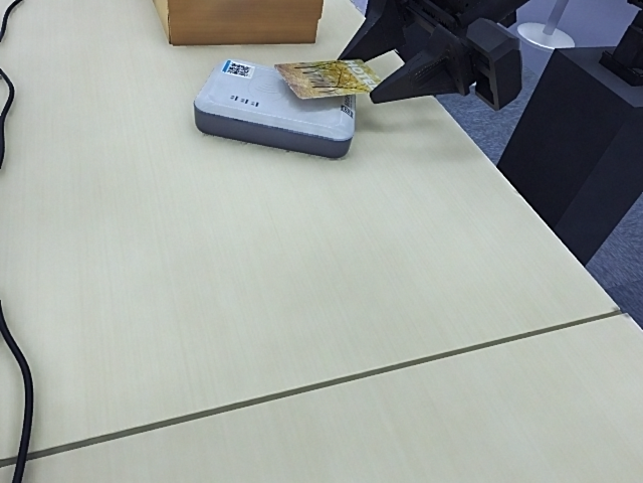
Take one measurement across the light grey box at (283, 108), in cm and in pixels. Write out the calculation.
True size ≈ 12.4 cm
Edges: (200, 92), (354, 123)
Size in pixels = √((354 − 200)² + (123 − 92)²) = 157 px
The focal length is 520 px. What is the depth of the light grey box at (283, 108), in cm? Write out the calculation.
Depth = focal length × true size ÷ size in pixels = 520 × 12.4 ÷ 157 = 41.1 cm
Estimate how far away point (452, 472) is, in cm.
25.3
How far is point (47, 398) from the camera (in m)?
0.247
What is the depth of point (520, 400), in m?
0.288
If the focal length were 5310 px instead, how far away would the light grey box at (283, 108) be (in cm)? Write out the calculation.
Depth = focal length × true size ÷ size in pixels = 5310 × 12.4 ÷ 157 = 419.4 cm
